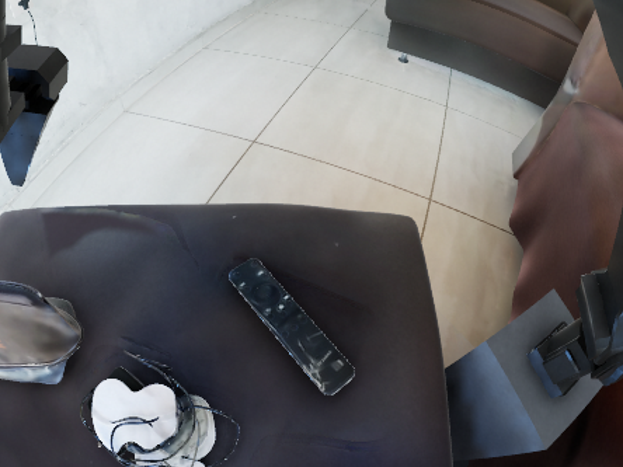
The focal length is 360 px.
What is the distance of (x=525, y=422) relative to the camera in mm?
295

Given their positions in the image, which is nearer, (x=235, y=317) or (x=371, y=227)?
(x=235, y=317)

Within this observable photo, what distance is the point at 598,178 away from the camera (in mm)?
585

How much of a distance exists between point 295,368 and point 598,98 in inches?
42.76

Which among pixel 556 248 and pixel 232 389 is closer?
pixel 232 389

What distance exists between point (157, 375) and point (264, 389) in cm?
10.0

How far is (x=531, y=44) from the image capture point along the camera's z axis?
4.114ft

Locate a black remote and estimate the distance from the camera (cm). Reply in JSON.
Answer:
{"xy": [292, 317], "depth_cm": 31.2}

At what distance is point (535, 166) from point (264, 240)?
3.245 ft

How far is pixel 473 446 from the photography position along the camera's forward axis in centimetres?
39.4

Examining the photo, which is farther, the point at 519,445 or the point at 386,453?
the point at 519,445

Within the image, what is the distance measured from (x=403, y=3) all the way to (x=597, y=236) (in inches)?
52.70

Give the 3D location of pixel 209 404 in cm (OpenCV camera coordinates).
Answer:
(-8.7, 14.9, 27.8)

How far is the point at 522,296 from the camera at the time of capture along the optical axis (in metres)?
0.76

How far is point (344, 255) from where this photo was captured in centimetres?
38.1

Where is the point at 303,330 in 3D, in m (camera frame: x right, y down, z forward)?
(-0.006, 0.085, 0.306)

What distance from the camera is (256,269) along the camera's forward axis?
1.109ft

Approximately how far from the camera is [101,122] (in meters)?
1.19

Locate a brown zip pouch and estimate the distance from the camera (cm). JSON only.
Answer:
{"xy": [30, 348], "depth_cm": 22.8}
